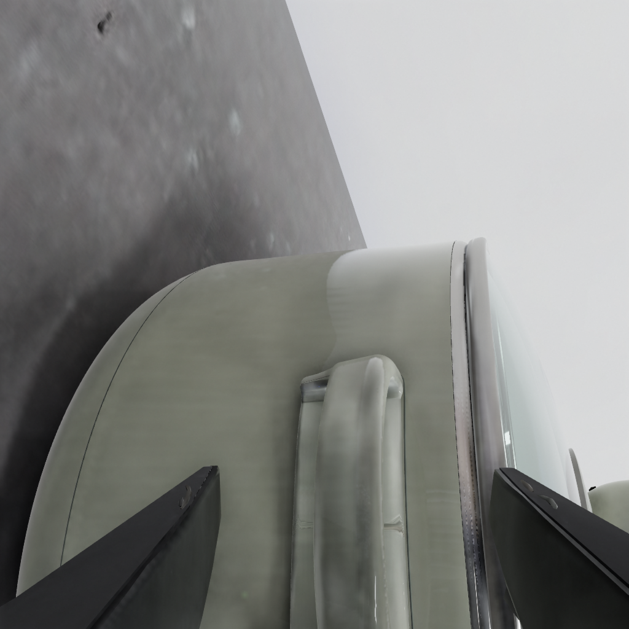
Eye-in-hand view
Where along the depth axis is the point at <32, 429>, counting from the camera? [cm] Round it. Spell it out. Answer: Eighteen centimetres
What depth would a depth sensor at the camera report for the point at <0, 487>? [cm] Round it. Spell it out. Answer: Sixteen centimetres
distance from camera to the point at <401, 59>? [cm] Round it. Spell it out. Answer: Fifty centimetres
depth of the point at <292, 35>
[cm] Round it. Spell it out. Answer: Forty-eight centimetres
